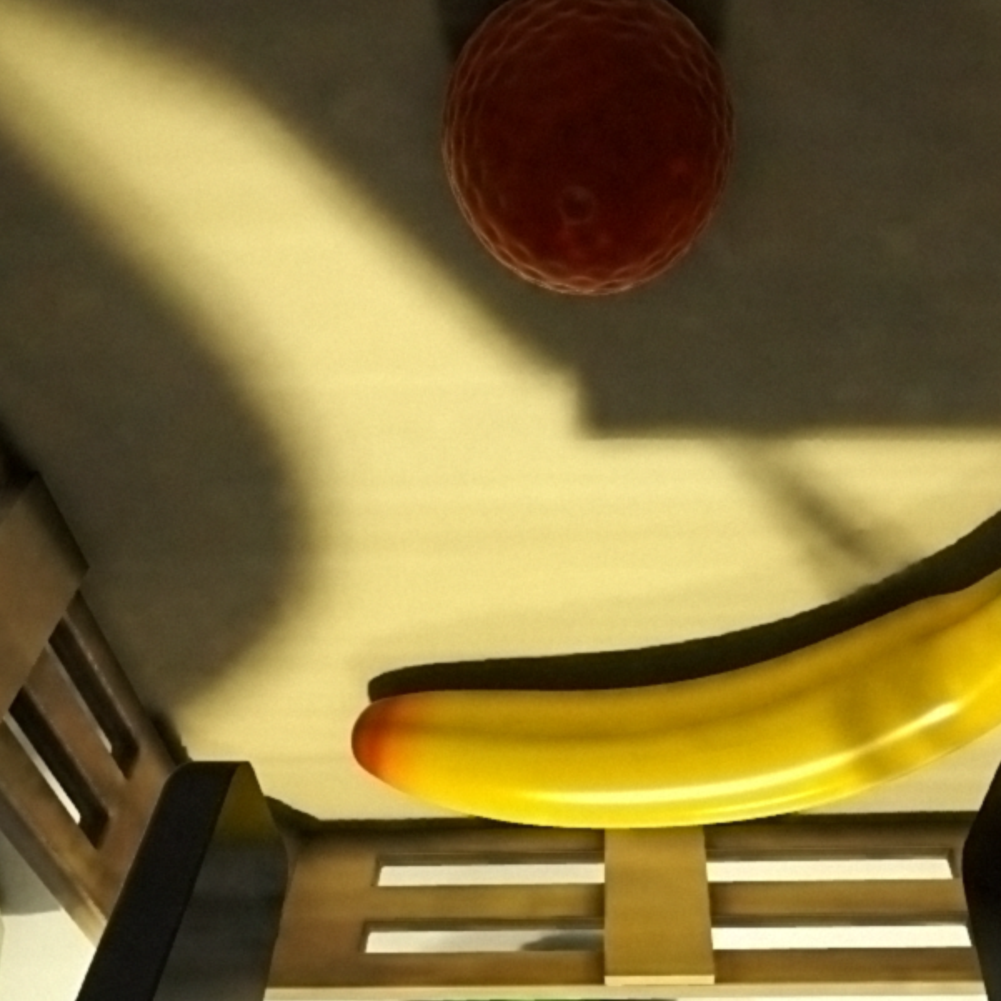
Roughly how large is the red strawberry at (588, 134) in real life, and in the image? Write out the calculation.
Real size ~ 4.3 cm
Edges: (479, 25), (696, 241)
Size in the image = sqrt((696 - 479)**2 + (241 - 25)**2) = 306 px
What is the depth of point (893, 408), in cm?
20.4
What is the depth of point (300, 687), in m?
0.263
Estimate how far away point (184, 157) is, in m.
0.170
